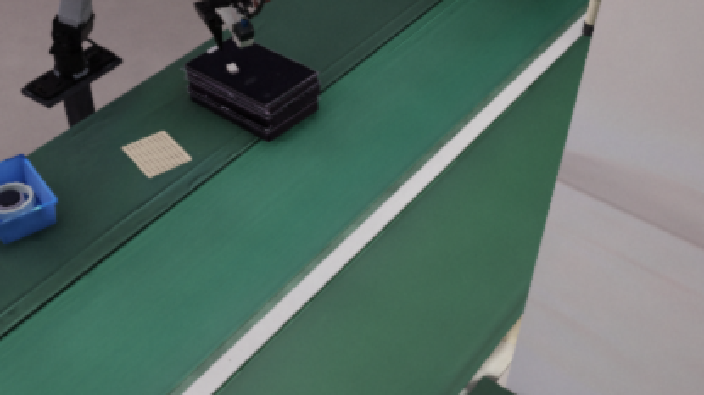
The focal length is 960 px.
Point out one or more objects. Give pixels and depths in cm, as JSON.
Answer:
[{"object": "dotted sheet", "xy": [148, 153], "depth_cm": 192.7}]

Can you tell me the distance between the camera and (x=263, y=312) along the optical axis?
1.636 meters

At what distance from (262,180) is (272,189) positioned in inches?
1.25

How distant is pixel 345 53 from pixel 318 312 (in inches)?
30.28

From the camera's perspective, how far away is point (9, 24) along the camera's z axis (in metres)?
3.560

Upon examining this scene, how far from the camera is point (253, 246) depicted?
174.5 centimetres

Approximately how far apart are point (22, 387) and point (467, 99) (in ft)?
3.559

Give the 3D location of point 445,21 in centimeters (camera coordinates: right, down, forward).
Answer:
(22.5, -42.5, 231.4)

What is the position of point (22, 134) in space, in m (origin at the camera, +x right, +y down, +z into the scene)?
(-1.051, -0.201, 3.105)

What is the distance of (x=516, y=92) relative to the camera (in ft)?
6.915

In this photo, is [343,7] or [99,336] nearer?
[99,336]

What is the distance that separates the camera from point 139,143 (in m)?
1.953

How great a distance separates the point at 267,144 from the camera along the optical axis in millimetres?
1955

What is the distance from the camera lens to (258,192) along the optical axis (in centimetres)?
185.1

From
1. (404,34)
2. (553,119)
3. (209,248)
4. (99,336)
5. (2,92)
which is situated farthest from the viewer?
(2,92)

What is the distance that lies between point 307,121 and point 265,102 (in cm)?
13.8

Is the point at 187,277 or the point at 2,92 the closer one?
the point at 187,277

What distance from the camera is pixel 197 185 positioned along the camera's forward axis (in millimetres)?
1852
